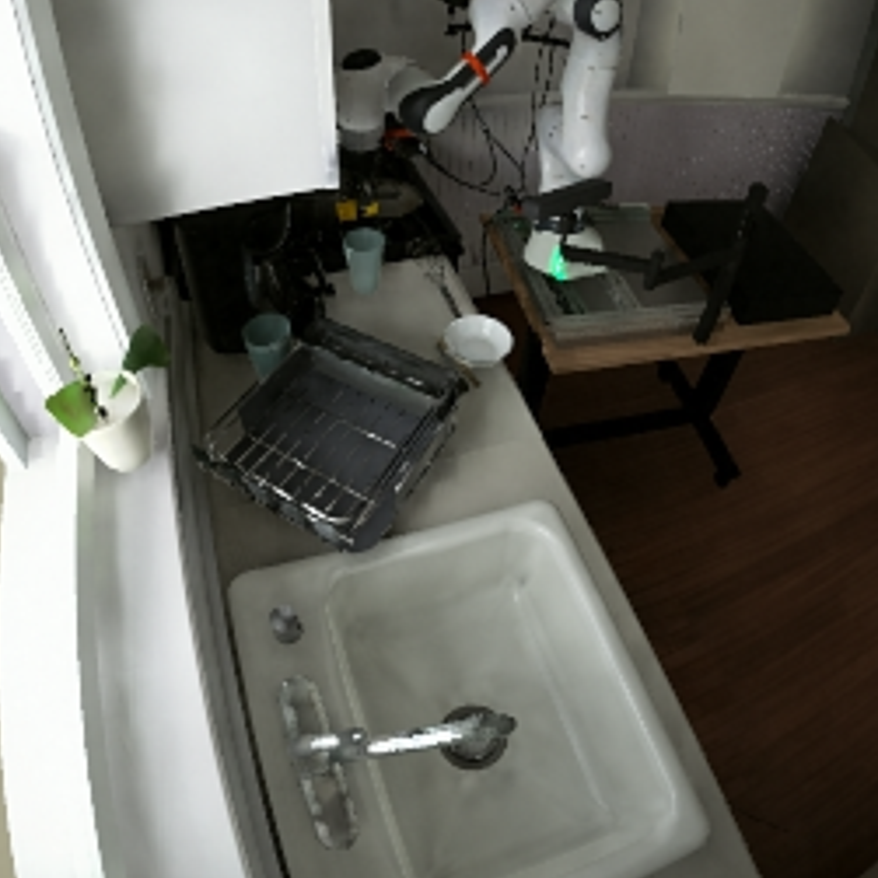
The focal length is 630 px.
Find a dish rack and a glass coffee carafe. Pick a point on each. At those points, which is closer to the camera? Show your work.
Dish rack: at (358, 491), depth ~ 100.2 cm
Glass coffee carafe: at (278, 299), depth ~ 123.0 cm
Depths: 100.2 < 123.0
Answer: dish rack
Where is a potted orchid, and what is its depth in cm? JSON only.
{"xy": [78, 411], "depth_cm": 59.6}
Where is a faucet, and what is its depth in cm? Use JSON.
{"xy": [337, 834], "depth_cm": 64.4}
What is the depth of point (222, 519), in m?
0.996
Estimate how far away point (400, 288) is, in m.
1.410
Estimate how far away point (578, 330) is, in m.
1.409
